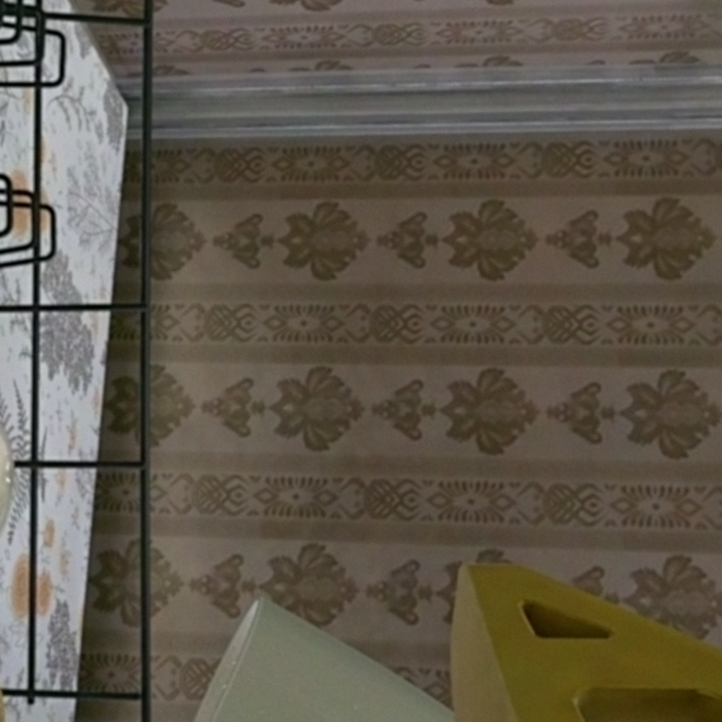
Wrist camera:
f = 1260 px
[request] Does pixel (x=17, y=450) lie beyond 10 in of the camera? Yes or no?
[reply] Yes
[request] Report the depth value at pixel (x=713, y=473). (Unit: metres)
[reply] 0.964
